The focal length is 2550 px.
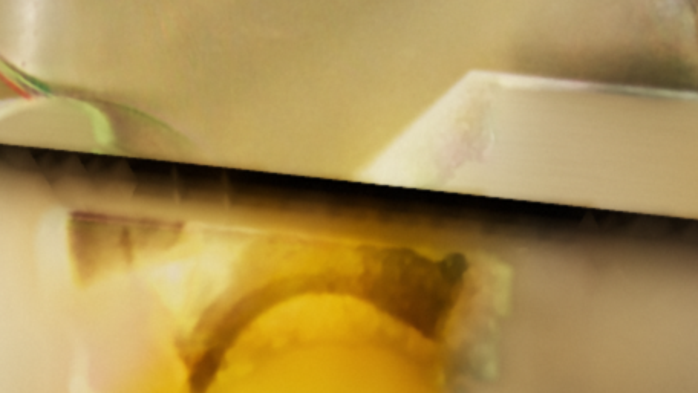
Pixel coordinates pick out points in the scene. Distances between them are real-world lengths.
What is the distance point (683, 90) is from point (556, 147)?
0.630 ft

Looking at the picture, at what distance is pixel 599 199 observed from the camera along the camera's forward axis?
10.903 ft

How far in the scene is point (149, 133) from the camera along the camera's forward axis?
11.360 ft

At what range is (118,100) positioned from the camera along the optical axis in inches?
135.76

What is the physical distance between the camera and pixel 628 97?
10.609ft

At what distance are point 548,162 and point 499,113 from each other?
0.092m

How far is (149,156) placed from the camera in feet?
11.422

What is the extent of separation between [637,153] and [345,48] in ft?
1.317

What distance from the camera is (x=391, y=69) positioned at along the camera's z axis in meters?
3.309

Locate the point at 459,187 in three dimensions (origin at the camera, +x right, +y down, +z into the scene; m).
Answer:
(0.147, -0.012, 3.372)

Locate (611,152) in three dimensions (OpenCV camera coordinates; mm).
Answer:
(338, -57, 3282)

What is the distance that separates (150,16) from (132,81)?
0.352ft

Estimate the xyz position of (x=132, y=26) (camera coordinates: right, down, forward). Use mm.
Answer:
(-287, -225, 3383)

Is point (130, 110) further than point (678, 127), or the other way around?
point (130, 110)

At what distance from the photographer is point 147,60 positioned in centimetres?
340.4

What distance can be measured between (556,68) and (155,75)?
549mm

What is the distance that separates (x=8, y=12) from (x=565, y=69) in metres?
0.759

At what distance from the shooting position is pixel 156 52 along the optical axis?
339.3 centimetres

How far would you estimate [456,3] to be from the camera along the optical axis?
3233 millimetres
